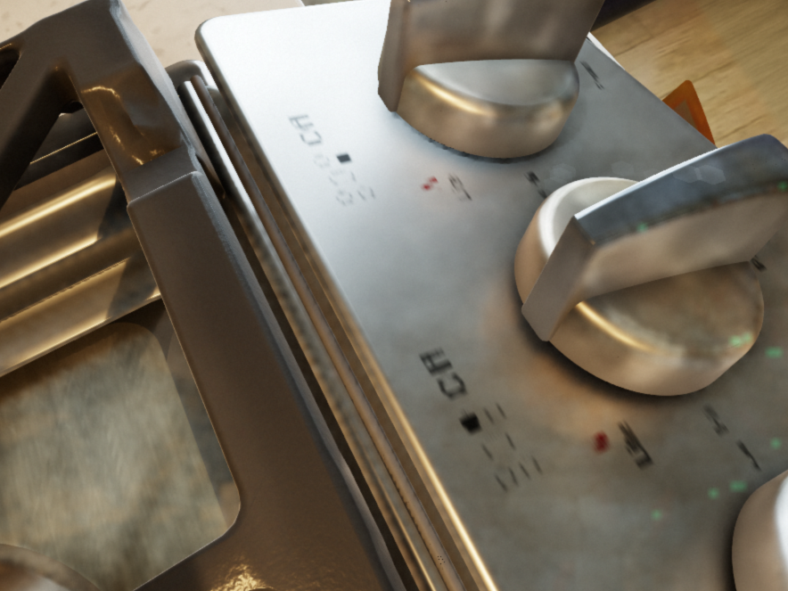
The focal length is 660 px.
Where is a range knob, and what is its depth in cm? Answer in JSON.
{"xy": [596, 266], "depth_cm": 11.4}
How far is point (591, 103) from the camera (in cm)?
18.2
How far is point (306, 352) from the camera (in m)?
0.144
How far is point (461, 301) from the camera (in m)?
0.136
